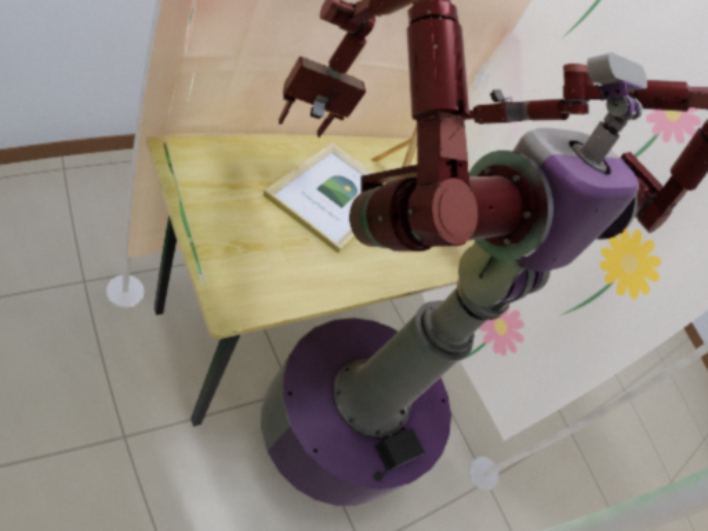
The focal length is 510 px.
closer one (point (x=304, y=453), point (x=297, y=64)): point (x=297, y=64)
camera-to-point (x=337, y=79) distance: 105.5 cm
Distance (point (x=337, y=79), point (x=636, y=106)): 61.2 cm
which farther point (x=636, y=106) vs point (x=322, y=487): point (x=322, y=487)
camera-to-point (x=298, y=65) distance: 102.5 cm
